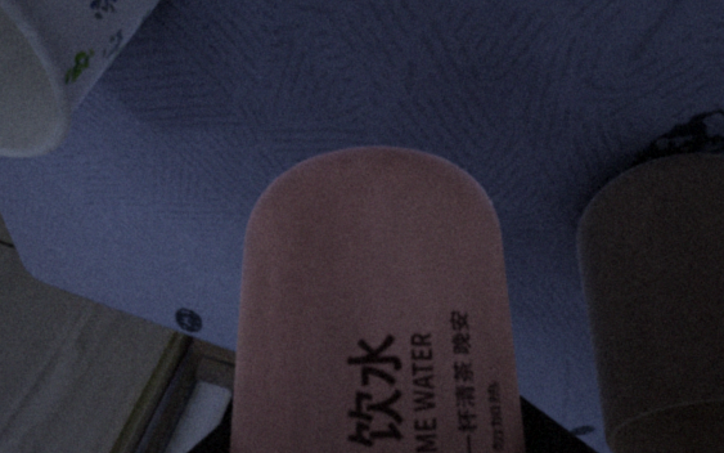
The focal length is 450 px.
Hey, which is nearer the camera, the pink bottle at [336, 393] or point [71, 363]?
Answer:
the pink bottle at [336, 393]
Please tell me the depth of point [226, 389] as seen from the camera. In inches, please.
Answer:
about 28.6 inches
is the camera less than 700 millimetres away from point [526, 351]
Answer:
yes
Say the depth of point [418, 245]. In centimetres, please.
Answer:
about 7.9 centimetres
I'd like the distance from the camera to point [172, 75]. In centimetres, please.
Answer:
about 21.0 centimetres
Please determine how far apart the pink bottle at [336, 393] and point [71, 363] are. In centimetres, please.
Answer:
about 62.4 centimetres
